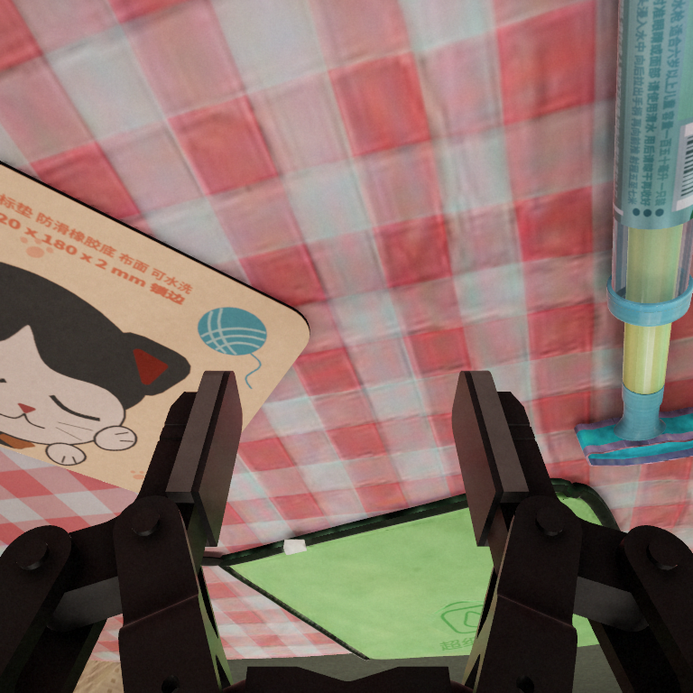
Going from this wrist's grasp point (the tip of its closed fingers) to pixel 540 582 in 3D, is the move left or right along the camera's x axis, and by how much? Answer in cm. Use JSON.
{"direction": "right", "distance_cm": 3.3}

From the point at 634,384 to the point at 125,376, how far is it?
25.8cm

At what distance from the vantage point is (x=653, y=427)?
259 mm

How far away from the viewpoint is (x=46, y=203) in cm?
21.2

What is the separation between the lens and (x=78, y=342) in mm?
263

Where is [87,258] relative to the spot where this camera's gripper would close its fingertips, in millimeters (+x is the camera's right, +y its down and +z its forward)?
(-116, -54, 94)

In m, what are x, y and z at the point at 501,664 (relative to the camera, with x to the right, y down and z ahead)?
(0.022, 0.045, 0.073)

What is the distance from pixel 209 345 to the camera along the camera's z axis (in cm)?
25.9

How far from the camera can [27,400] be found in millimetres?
295

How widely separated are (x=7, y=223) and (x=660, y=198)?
255 mm

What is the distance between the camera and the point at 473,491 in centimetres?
11.8

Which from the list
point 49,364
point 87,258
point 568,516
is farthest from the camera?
point 49,364

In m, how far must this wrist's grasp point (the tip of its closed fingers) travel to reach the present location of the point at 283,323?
0.12

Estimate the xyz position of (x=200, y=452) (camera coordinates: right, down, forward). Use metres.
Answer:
(-0.031, 0.022, 0.108)

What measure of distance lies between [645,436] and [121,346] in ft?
0.90

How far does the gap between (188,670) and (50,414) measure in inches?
10.91

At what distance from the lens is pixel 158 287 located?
23.7 centimetres

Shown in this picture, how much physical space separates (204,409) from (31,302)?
180 millimetres

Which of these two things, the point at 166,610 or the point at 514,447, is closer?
the point at 166,610

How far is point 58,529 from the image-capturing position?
94 millimetres

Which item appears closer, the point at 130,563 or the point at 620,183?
the point at 130,563

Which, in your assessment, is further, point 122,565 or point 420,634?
point 420,634

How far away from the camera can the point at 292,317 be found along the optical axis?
24.4 centimetres

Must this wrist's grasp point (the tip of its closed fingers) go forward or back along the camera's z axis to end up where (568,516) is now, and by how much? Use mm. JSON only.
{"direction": "back", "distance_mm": 39}

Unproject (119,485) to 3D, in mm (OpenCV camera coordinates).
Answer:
(-155, 95, 349)

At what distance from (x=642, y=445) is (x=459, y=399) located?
18.5 cm

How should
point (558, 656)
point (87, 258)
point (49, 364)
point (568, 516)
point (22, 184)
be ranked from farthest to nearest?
point (49, 364) > point (87, 258) > point (22, 184) > point (568, 516) > point (558, 656)
